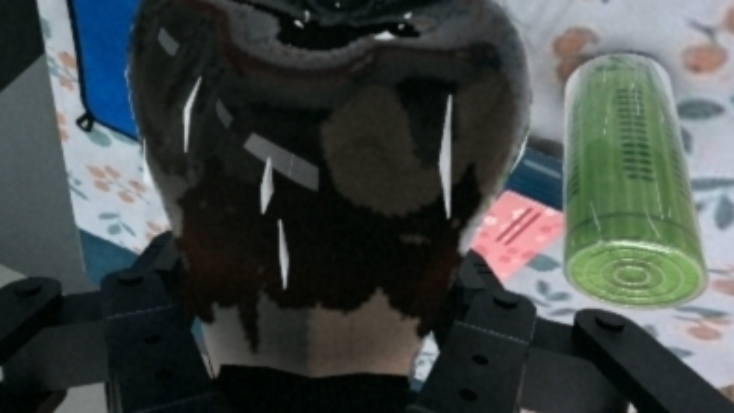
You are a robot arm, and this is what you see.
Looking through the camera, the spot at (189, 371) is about eight centimetres away.
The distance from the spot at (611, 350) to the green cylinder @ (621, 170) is eighteen centimetres.
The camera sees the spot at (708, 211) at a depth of forty centimetres.
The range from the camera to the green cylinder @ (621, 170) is twenty-six centimetres.
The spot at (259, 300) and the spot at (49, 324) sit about five centimetres from each other.
